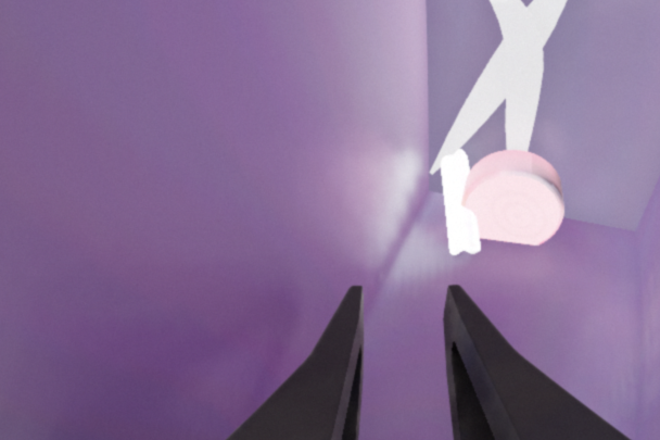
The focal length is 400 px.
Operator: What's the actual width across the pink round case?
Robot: roughly 4.4 cm
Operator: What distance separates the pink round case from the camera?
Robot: It's 16.8 cm away.
